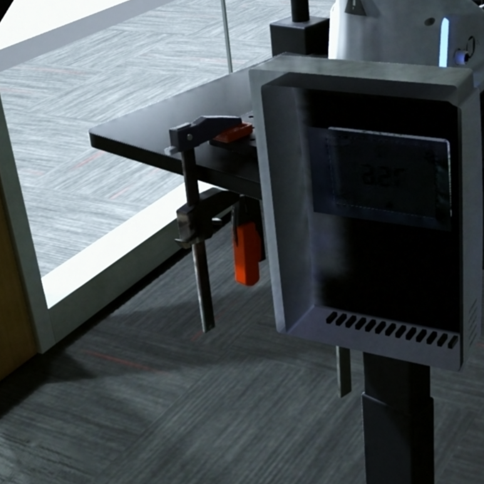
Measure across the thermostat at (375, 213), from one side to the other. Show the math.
Physical span ≈ 8.8 cm
Edges: (264, 213), (482, 213)
Span in the image = 482 - 264 = 218 px
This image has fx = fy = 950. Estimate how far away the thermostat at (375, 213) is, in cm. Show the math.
Distance from the camera = focal length * physical span / span in the image = 950 * 8.8 / 218 = 38.3 cm
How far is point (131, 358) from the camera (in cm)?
223.5
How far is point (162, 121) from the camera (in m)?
1.109
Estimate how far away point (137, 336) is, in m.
2.320
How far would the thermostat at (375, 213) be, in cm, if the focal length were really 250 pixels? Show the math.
Distance from the camera = focal length * physical span / span in the image = 250 * 8.8 / 218 = 10.1 cm
